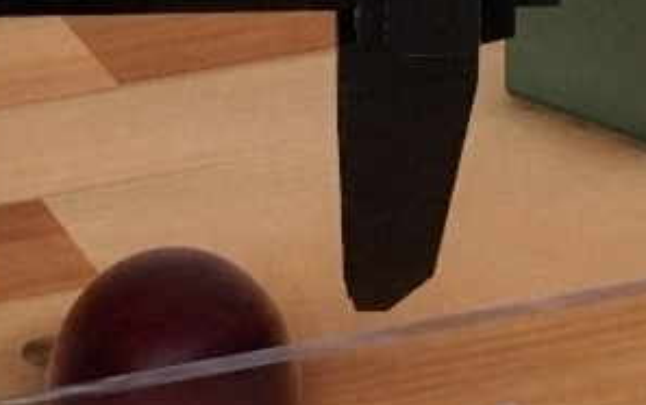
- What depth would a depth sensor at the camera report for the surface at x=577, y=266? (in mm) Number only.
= 635
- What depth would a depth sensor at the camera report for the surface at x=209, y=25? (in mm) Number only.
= 710
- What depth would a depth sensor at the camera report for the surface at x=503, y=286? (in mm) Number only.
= 630
